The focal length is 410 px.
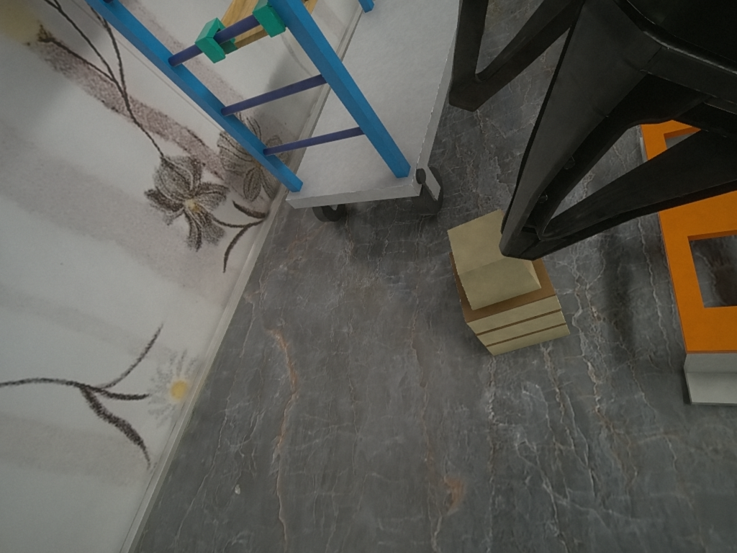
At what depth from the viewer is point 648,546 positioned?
0.650 ft

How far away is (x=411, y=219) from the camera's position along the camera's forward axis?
37.2 centimetres

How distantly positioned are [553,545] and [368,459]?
0.123 metres

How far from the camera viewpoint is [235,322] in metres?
0.434

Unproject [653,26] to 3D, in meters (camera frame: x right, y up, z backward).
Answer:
(0.047, 0.041, -0.068)

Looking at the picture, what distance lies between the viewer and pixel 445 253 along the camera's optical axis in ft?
1.102

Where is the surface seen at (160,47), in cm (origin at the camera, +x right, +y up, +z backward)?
(-13.5, 14.9, -26.5)

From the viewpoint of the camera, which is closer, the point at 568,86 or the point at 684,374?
the point at 568,86

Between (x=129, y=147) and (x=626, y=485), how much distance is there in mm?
479

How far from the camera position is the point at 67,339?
1.188 feet

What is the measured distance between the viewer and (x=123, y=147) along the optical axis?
1.313 ft

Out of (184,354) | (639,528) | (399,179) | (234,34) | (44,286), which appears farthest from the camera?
(184,354)

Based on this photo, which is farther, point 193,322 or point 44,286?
point 193,322

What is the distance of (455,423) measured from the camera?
27.0 cm

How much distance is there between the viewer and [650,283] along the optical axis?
0.250 m

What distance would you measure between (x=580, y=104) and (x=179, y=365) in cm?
45.5

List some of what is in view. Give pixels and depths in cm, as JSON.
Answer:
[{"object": "beige square container", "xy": [493, 282], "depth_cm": 21.6}, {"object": "trolley", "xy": [407, 76], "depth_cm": 37.0}]

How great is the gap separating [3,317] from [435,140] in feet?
1.320
